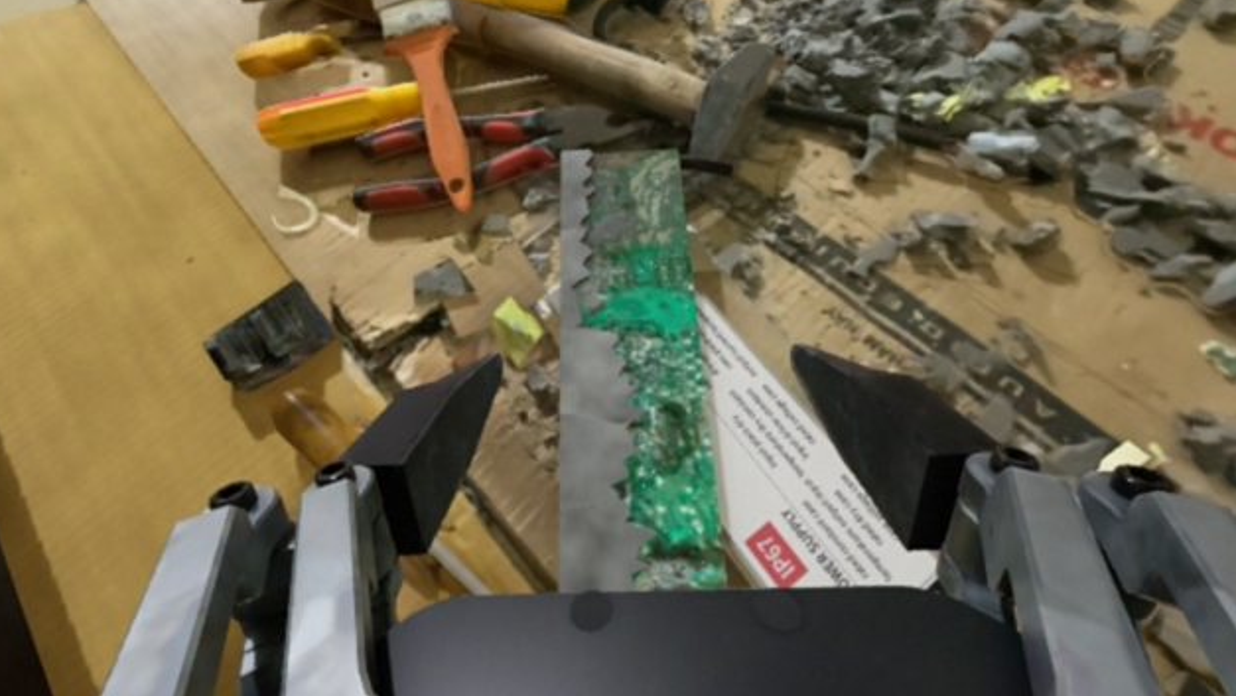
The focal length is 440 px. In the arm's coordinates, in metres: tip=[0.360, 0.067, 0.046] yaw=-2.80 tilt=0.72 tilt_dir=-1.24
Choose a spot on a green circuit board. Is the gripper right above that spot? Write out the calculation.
Green circuit board: pixel (659, 328)
Where the gripper would land: (639, 386)
Gap right in the picture ≈ 0.010 m
Gap up in the picture ≈ 0.026 m
Picture right, in the arm's axes = (cos(yaw), sin(yaw)) = (cos(-2.80), sin(-2.80)) = (-0.942, -0.335)
Picture up, in the arm's axes = (-sin(yaw), cos(yaw)) = (0.335, -0.942)
Move = gap right × picture right + gap up × picture up = 0.010 × (-0.942, -0.335) + 0.026 × (0.335, -0.942) = (-0.001, -0.028) m
Target = tip + move = (0.360, 0.067) + (-0.001, -0.028) = (0.359, 0.039) m
Length of the move = √((-0.001)² + (-0.028)²) = 0.028 m
Lined up (within 0.02 m)? 0.028 ≥ 0.02, so no
